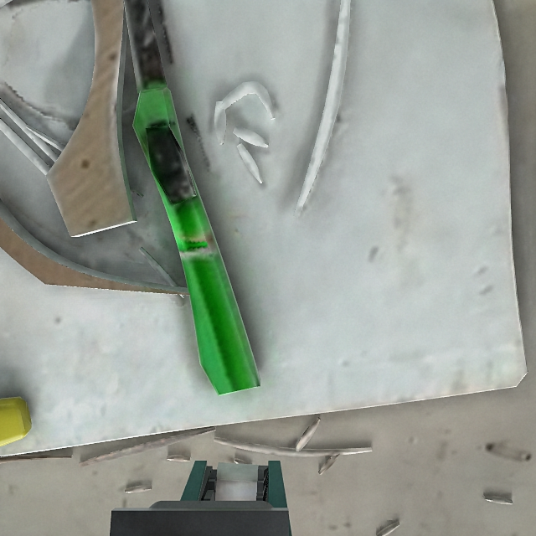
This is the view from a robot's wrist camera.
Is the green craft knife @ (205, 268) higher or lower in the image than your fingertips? higher
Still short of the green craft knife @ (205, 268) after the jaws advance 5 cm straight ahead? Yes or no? no
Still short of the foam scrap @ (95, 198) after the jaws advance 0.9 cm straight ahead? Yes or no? yes
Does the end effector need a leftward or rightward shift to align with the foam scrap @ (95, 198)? left
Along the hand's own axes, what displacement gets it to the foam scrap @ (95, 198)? left 5.0 cm; up 10.0 cm; forward 2.1 cm
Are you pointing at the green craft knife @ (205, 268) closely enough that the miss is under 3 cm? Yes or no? no
